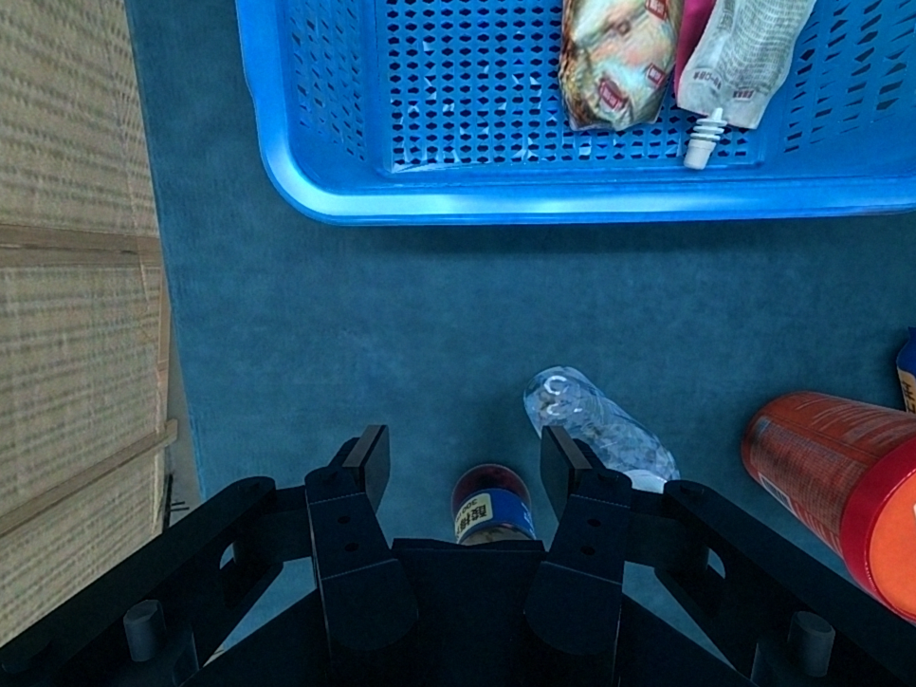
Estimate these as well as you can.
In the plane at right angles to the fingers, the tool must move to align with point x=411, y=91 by 0.038 m left and 0.190 m up.
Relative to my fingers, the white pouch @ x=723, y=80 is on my right.
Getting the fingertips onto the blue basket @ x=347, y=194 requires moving 0.058 m left, 0.103 m up and 0.073 m forward.
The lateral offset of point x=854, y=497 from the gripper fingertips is 0.218 m right.
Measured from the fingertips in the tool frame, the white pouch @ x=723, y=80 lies 0.159 m right, 0.181 m up and 0.146 m forward.
